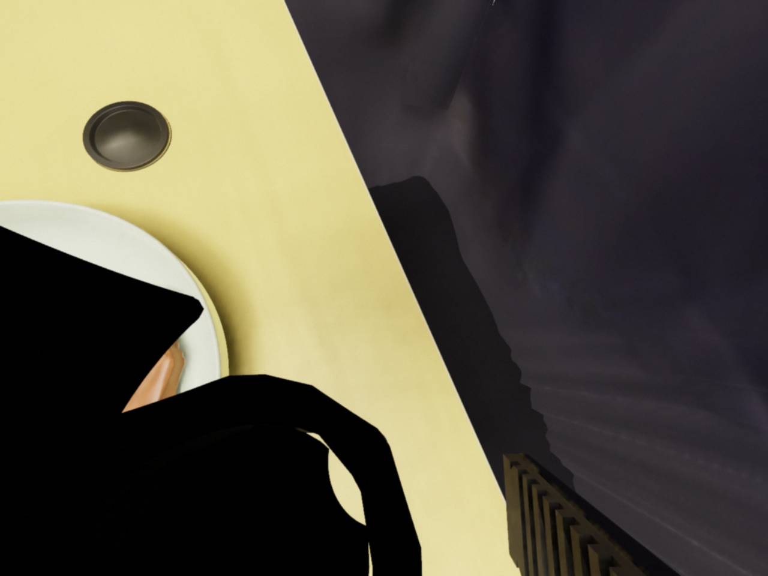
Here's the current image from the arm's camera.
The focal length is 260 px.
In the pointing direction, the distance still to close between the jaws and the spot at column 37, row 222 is 6 cm.
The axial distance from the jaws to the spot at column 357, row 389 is 10 cm.
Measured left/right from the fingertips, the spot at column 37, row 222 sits 19 cm left.
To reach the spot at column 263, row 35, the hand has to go left.
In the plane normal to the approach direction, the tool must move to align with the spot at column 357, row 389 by 1 cm left and 1 cm up.
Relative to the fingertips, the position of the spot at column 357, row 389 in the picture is higher.
